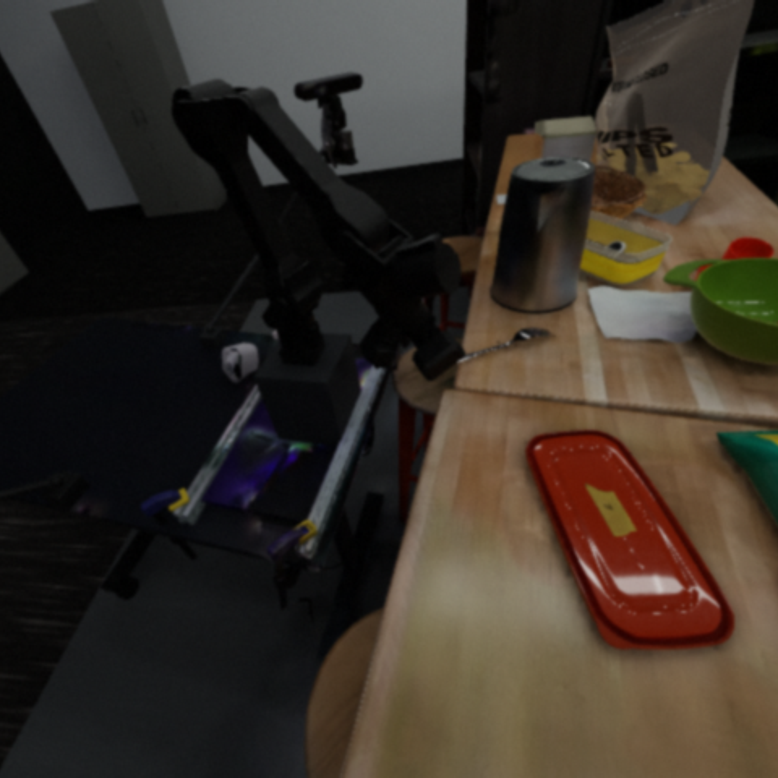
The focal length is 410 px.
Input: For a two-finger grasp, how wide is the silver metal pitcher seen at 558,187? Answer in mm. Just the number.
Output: 133
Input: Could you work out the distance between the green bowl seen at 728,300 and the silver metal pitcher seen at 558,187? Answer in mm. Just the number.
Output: 322
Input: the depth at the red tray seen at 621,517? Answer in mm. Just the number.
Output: 422
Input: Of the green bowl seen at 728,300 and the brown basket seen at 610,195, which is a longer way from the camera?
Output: brown basket
